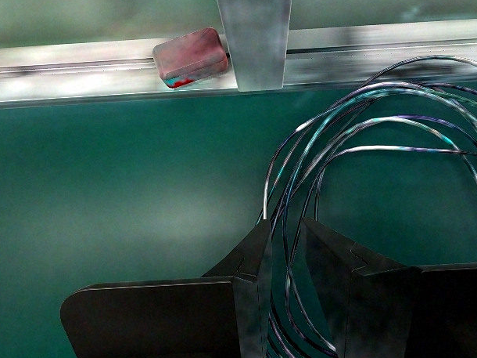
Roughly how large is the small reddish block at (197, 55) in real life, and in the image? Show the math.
Physical size ≈ 4.0 cm
Opposite edges: (157, 69), (222, 47)
Size in pixels = √((222 - 157)² + (69 - 47)²) = 69 px
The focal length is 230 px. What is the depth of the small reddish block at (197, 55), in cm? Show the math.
Depth = focal length × physical size / size in pixels = 230 × 4.0 / 69 = 13.3 cm
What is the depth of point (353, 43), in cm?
14.4
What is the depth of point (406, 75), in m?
0.141
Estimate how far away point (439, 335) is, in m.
0.037
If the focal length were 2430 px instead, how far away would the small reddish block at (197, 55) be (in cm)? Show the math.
Depth = focal length × physical size / size in pixels = 2430 × 4.0 / 69 = 140.9 cm
